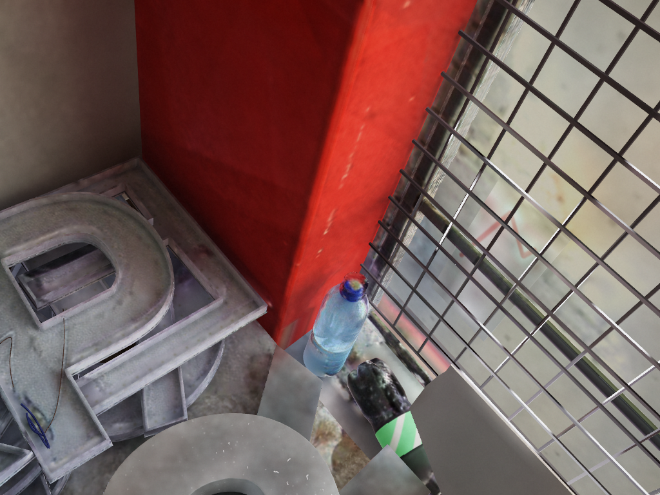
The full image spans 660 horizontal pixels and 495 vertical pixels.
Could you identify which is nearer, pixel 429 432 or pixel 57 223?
pixel 429 432

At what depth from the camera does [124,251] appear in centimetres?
78.4

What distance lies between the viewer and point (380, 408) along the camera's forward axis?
83.1 centimetres

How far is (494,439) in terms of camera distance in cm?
66.4

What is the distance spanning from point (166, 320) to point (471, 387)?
387 mm

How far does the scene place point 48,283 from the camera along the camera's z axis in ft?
2.480

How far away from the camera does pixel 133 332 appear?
0.724 meters

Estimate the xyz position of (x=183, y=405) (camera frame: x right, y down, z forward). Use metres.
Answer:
(-0.170, 0.182, 0.725)

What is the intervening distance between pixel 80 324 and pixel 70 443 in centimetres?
13.7

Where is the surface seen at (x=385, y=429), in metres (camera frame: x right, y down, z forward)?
(0.073, 0.239, 0.821)

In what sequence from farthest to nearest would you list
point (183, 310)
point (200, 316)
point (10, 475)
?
point (183, 310) → point (200, 316) → point (10, 475)

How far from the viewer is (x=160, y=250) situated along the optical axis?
2.612ft

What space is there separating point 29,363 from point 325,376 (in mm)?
389

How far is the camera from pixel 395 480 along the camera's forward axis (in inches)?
28.40

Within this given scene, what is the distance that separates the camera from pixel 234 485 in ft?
2.165

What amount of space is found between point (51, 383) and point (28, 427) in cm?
5.0

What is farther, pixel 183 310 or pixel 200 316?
pixel 183 310
